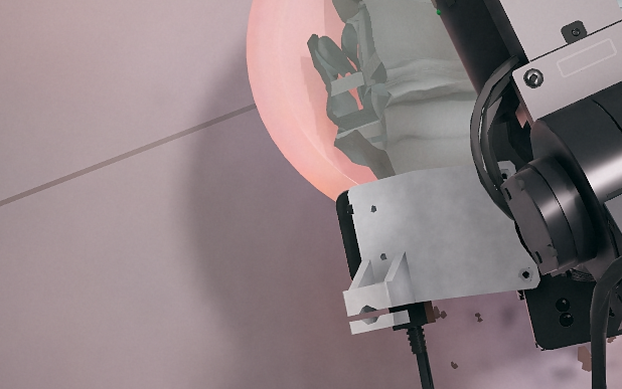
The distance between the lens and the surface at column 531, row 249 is 52 cm.
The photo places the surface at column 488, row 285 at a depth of 66 cm.
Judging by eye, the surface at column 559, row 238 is 49 cm from the camera.
